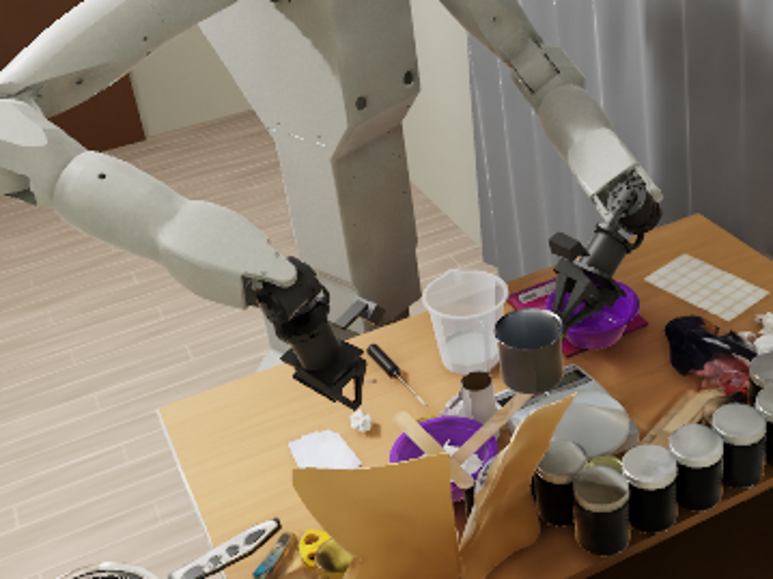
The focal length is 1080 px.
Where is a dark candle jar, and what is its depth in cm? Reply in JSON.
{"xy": [737, 465], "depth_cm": 150.6}
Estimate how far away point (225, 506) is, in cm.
159.0
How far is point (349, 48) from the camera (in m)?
1.759
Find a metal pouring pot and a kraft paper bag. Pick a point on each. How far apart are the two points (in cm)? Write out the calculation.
Metal pouring pot: pixel (541, 366), depth ≈ 151.9 cm
Kraft paper bag: pixel (414, 560), depth ≈ 137.2 cm
Difference in the image plane ≈ 28.2 cm
Depth difference = 151.9 - 137.2 = 14.7 cm
Straight-line distance = sqrt(difference in the image plane^2 + depth difference^2) = sqrt(28.2^2 + 14.7^2) = 31.8 cm
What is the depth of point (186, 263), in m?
1.320
